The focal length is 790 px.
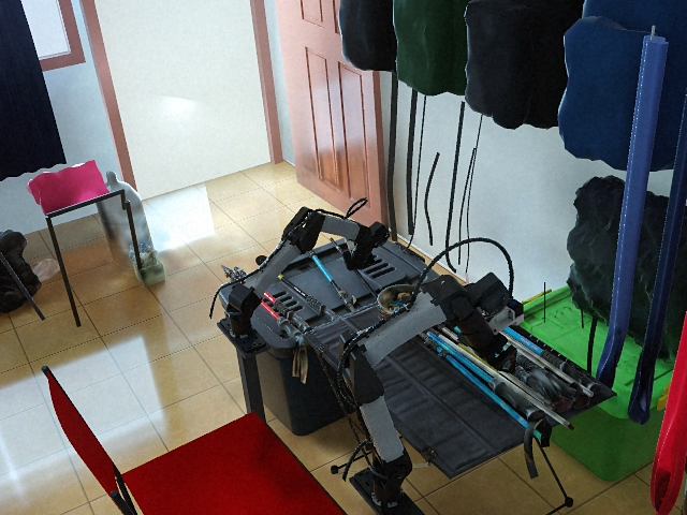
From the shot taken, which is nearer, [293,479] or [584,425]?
[293,479]

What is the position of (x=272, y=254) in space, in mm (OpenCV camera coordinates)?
(-216, -8, 2403)

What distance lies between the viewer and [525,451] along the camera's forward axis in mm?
1969

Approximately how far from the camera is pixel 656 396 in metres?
2.28

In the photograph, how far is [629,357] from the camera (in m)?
2.45

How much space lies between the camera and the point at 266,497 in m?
2.07

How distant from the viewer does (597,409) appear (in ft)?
7.63

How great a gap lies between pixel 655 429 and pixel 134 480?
61.01 inches

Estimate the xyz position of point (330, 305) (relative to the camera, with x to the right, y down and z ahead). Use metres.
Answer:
(-0.046, 0.162, 2.695)

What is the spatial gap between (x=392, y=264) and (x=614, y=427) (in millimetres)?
958

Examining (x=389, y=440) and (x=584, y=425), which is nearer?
(x=389, y=440)

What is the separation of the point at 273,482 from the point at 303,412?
60.0 cm

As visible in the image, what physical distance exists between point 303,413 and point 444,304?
1.25 meters

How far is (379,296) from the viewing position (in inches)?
98.30

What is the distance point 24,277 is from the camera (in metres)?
3.59

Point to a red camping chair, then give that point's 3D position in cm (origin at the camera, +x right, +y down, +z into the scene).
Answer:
(240,453), at (-28.3, 54.2, 219.5)

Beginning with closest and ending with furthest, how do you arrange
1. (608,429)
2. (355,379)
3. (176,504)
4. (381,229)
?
(355,379) < (176,504) < (608,429) < (381,229)

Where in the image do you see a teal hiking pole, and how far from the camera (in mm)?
(532, 379), 2117 mm

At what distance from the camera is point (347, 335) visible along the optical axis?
1.61 meters
